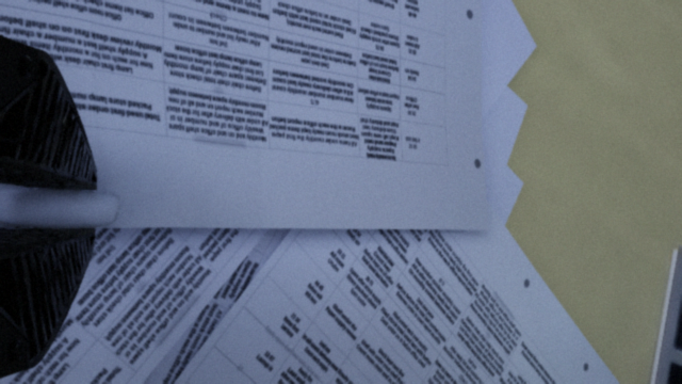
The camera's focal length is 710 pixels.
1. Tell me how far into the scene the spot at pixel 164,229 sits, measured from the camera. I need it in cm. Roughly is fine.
25cm
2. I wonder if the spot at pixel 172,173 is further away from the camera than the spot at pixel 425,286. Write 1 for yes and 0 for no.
0
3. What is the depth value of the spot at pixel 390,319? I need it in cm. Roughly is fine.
31cm
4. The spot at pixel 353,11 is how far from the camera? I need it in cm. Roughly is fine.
29cm
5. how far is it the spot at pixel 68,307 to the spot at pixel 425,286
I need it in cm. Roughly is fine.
19cm
